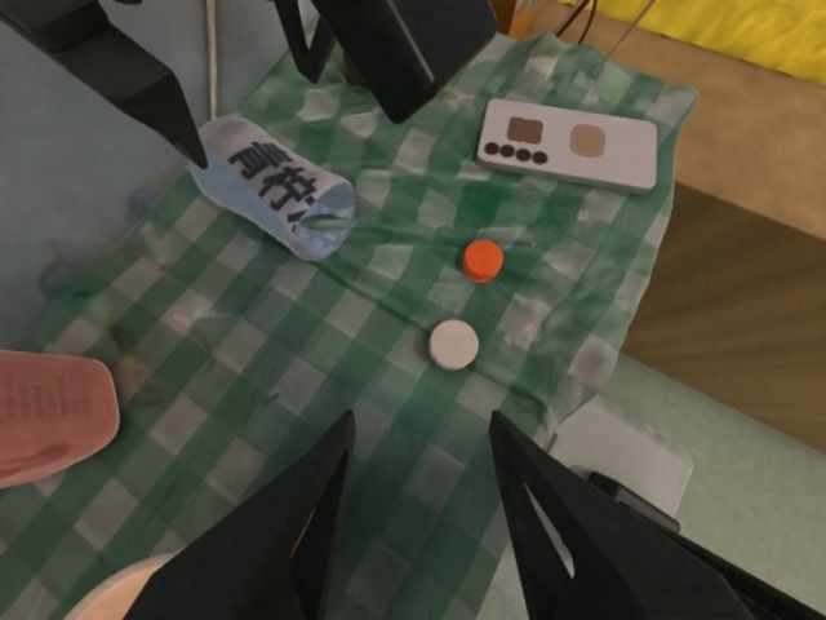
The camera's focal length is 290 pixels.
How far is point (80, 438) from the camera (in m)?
0.190
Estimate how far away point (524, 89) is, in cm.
30.2
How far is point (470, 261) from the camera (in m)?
0.233
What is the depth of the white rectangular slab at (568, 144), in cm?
26.9
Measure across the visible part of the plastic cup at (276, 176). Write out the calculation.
Real size ≈ 6.0 cm
Opposite edges: (248, 219), (292, 152)
Size in pixels = sqrt((292 - 248)^2 + (219 - 152)^2) = 80 px
